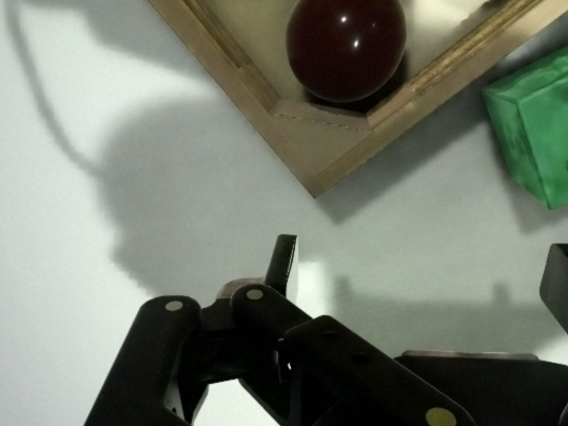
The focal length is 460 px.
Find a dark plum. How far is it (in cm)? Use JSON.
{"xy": [336, 51], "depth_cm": 18.6}
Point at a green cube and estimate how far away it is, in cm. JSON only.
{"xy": [567, 123], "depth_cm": 19.3}
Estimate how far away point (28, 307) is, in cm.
29.9
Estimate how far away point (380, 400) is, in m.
0.077
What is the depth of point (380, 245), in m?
0.276
